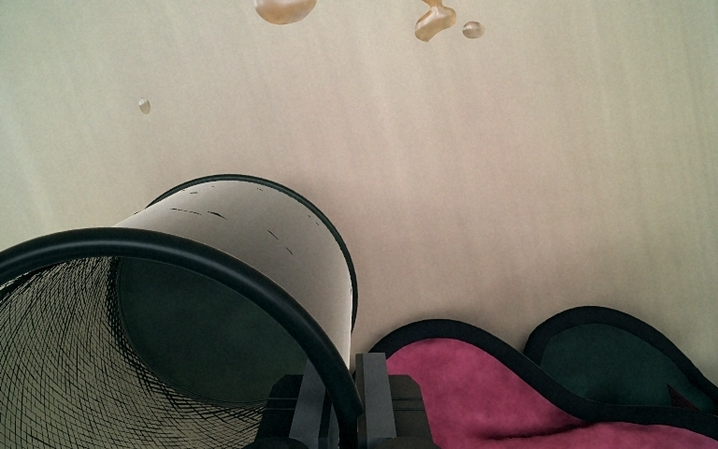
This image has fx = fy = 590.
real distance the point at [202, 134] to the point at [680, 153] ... 7.9 inches.
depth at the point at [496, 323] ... 10.2 inches.
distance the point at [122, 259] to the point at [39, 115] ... 3.1 inches.
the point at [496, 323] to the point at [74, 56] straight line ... 8.1 inches.
